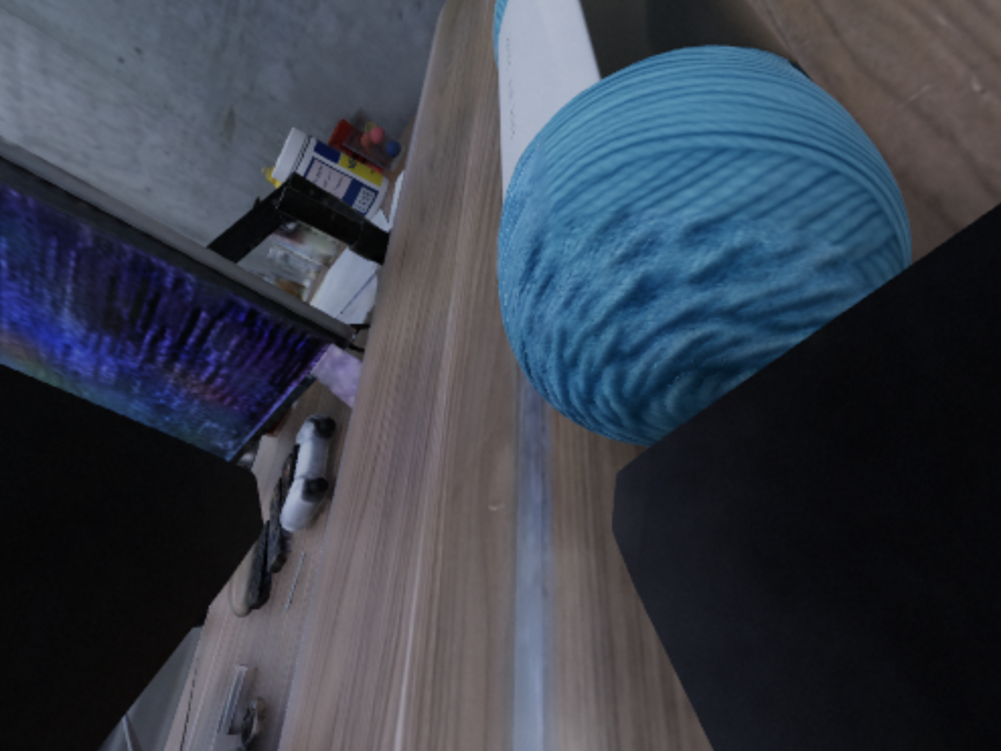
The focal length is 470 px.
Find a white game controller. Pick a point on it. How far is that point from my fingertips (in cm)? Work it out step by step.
Where the fingertips would meet: pixel (435, 499), depth ≈ 8.2 cm
White game controller: pixel (302, 494), depth ≈ 61.4 cm
Forward = object depth - fingertip depth = 61.4 - 8.2 = 53.2 cm
Right of the fingertips ≈ -22.8 cm
Down from the fingertips ≈ 15.4 cm
Total distance = √(forward² + right² + down²) = √(53.2² + (-22.8)² + 15.4²) = 59.9 cm
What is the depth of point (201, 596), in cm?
6.6
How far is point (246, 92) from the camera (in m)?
1.041
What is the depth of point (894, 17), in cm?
16.8
